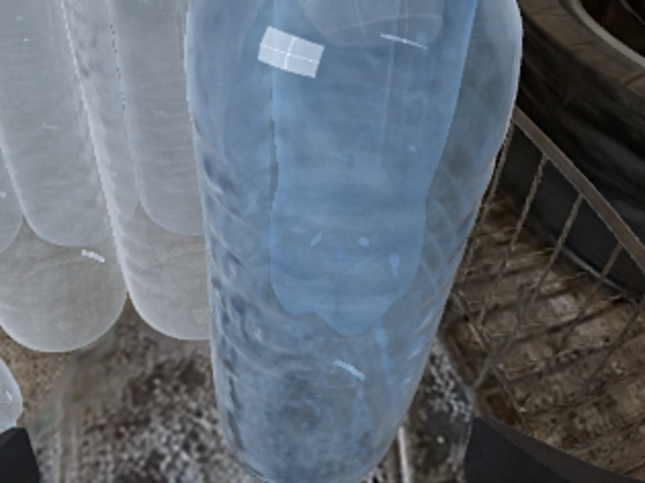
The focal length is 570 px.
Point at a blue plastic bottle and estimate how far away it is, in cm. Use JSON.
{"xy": [308, 129], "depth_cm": 7.8}
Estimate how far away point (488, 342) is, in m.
0.222
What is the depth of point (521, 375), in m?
0.207
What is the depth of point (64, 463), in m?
0.184
